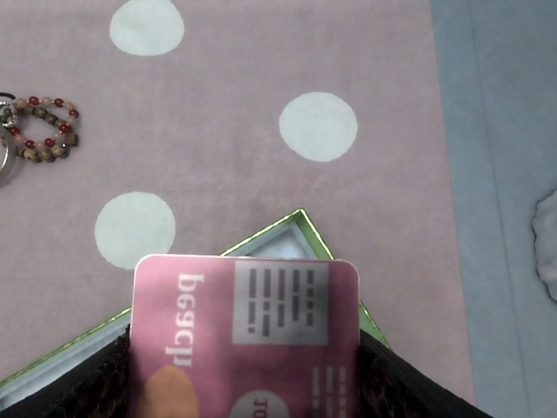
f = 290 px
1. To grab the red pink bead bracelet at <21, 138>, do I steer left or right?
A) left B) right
A
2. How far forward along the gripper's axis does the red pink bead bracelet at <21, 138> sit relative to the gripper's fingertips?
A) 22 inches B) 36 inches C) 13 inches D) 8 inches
D
